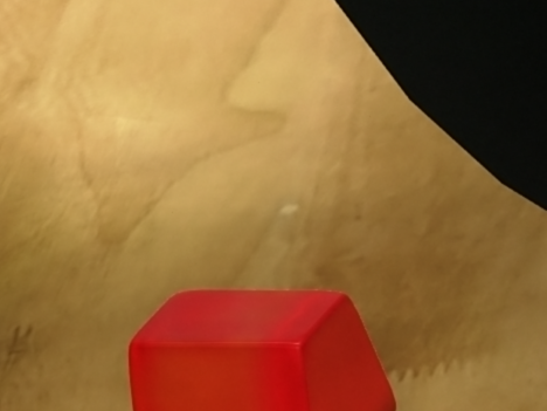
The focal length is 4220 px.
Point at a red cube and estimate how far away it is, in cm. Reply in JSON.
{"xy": [229, 382], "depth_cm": 82.7}
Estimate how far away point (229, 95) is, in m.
1.02
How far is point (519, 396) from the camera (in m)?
0.84
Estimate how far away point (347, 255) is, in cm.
92.3
